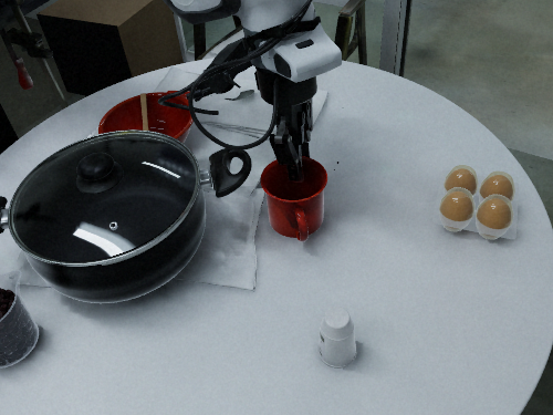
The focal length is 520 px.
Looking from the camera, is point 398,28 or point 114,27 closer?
point 398,28

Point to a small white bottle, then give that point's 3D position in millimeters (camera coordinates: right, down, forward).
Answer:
(342, 340), at (69, 140, 558)

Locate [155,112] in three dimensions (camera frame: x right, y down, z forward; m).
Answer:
(-0.216, -0.170, 0.914)

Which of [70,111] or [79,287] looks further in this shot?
[70,111]

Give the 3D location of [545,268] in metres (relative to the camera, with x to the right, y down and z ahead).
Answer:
(0.340, 0.076, 0.665)

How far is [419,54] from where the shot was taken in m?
2.375

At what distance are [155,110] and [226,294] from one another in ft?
1.324

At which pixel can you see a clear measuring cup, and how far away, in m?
[4,345], 0.589 m

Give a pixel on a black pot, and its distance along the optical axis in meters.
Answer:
(169,250), 0.630 meters

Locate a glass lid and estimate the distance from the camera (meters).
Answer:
[63, 218], 0.610 meters

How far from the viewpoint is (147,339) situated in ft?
2.081

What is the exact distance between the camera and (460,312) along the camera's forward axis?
0.630 meters

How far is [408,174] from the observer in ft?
2.632

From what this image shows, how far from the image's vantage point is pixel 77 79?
7.432ft

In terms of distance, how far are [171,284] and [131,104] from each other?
373 mm

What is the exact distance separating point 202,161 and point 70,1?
1709mm

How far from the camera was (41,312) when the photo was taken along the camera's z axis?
672 mm

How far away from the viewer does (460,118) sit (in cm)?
88.8

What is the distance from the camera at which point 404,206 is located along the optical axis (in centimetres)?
75.6

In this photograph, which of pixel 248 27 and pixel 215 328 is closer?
pixel 248 27

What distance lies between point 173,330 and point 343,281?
0.222 m
